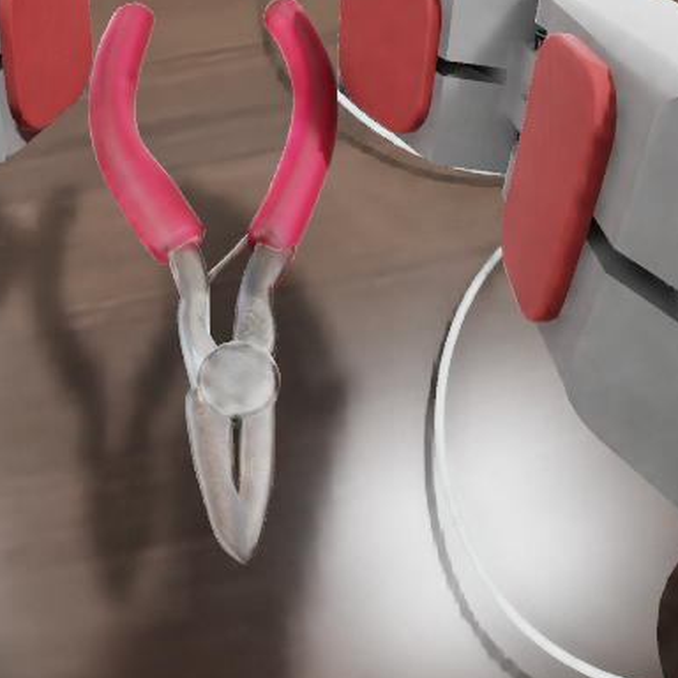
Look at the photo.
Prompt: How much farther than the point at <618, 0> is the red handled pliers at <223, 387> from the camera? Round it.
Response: 3 cm

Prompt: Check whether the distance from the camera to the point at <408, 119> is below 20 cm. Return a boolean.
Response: true

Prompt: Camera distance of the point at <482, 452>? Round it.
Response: 18 cm

